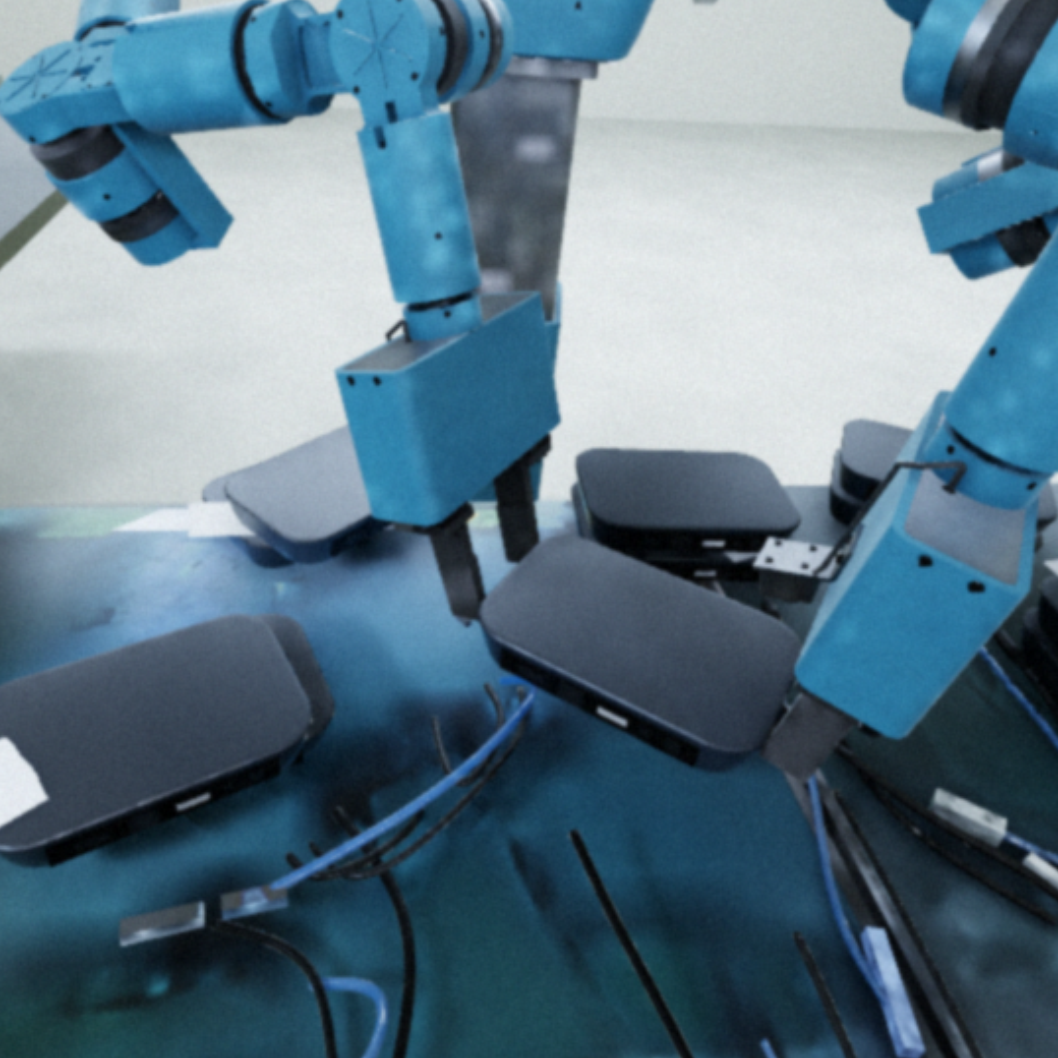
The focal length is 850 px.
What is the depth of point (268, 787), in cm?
48.4
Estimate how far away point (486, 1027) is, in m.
0.385
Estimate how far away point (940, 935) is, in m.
0.433
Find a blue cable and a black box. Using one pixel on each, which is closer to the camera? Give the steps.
Blue cable: pixel (889, 986), depth ~ 39.8 cm
Black box: pixel (706, 646), depth ~ 46.0 cm
Compare the depths: 39.8 < 46.0
Closer to the camera: blue cable
